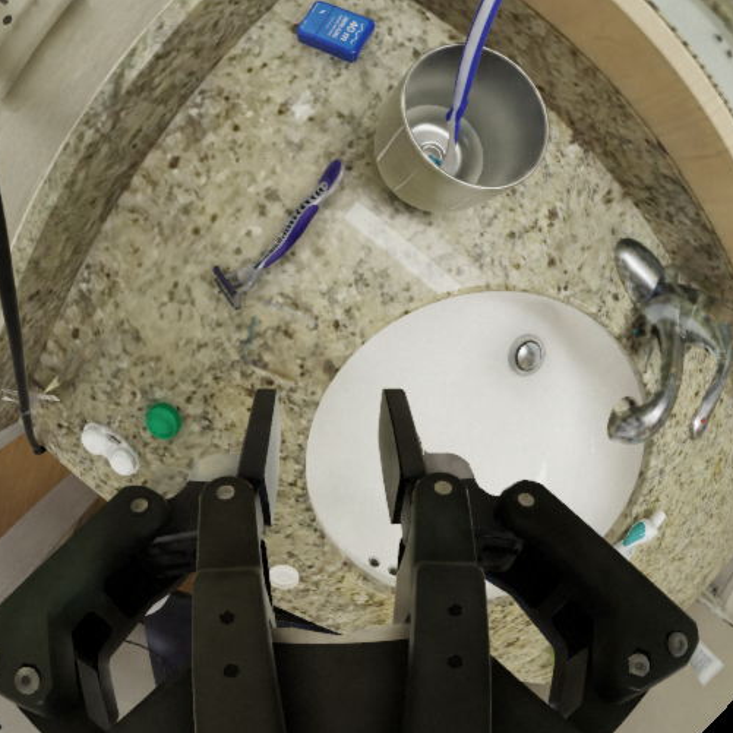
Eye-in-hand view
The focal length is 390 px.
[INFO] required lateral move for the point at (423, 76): Right
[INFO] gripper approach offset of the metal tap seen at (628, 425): 0.072 meters
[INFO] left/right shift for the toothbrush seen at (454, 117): Right by 0.071 meters
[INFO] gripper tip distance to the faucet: 0.306 meters
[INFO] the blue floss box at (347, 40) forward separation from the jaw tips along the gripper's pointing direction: 0.198 meters
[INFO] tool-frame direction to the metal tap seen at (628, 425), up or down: Down
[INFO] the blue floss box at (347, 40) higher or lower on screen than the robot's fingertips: Higher
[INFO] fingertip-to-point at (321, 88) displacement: Left by 0.001 meters, then up by 0.131 meters, then forward by 0.206 meters
